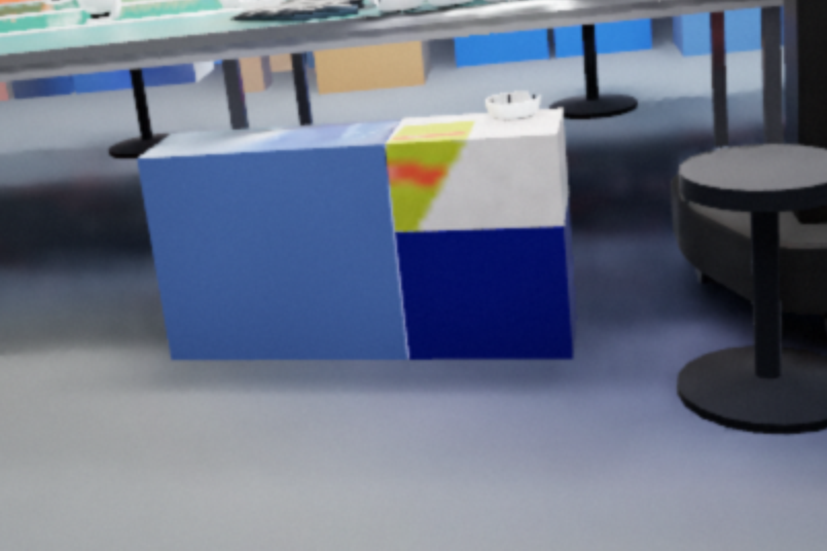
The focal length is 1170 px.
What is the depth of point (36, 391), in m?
2.730
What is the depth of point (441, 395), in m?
2.441
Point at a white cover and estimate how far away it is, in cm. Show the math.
Pixel: (515, 103)
Endpoints: (487, 106), (538, 106)
Size in the image = 538 - 487 = 51 px
True size ~ 11.1 cm
Depth = focal length * true size / size in the image = 1170 * 11.1 / 51 = 254.6 cm
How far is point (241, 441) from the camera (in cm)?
236.5
